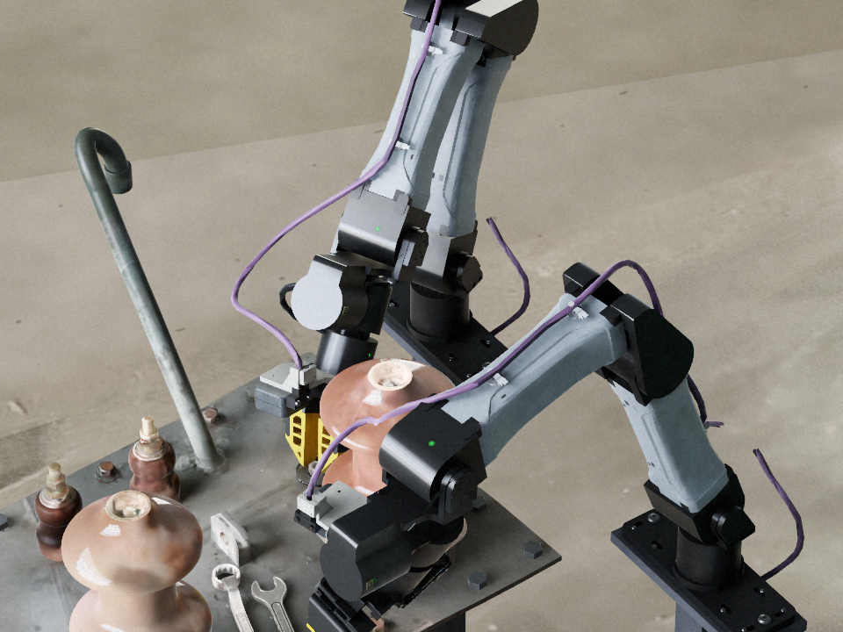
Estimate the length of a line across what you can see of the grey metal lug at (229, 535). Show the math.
Real span ≈ 5.8 cm
Opposite edges: (211, 516), (251, 558)
Span in pixels = √((251 - 211)² + (558 - 516)²) = 58 px
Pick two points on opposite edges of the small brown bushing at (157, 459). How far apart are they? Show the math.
Real span ≈ 4.7 cm
Opposite edges: (128, 461), (175, 458)
Span in pixels = √((175 - 128)² + (461 - 458)²) = 47 px
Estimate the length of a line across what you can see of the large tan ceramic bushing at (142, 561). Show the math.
Real span ≈ 12.4 cm
Opposite edges: (63, 561), (198, 561)
Span in pixels = 198 - 63 = 135 px
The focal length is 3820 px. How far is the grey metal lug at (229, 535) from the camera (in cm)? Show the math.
Depth = focal length × real span / span in pixels = 3820 × 5.8 / 58 = 382.0 cm
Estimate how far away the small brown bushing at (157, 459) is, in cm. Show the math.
Depth = focal length × real span / span in pixels = 3820 × 4.7 / 47 = 382.0 cm
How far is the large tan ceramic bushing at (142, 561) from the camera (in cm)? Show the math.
Depth = focal length × real span / span in pixels = 3820 × 12.4 / 135 = 350.9 cm
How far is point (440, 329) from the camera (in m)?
4.01
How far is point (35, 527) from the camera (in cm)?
383.1
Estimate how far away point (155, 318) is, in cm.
387.1
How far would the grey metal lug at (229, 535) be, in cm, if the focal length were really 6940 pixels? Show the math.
Depth = focal length × real span / span in pixels = 6940 × 5.8 / 58 = 694.0 cm
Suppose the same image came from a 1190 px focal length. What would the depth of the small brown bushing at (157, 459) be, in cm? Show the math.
Depth = focal length × real span / span in pixels = 1190 × 4.7 / 47 = 119.0 cm
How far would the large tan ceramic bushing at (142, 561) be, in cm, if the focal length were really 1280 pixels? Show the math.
Depth = focal length × real span / span in pixels = 1280 × 12.4 / 135 = 117.6 cm
